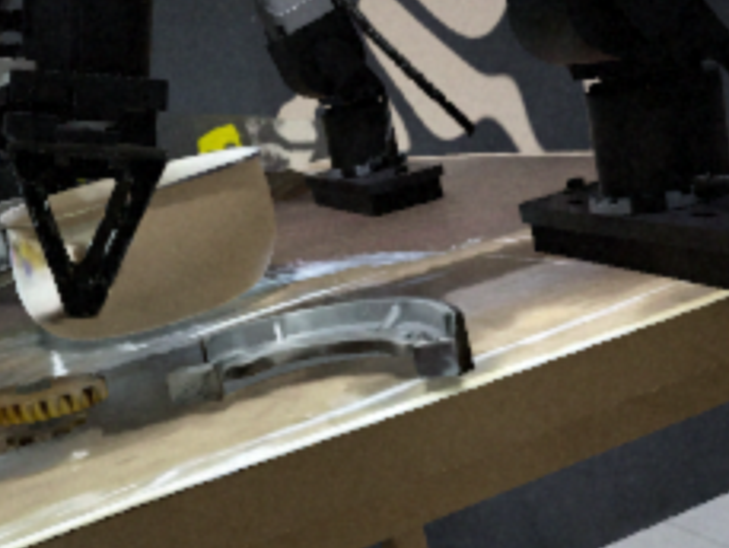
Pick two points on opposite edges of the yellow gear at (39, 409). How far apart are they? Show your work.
True size ~ 3.0 cm
Opposite edges: (32, 379), (47, 439)
Apparent size = sqrt((47 - 32)**2 + (439 - 379)**2) = 62 px
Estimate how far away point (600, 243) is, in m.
0.541
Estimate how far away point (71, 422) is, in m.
0.491
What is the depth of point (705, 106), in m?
0.487
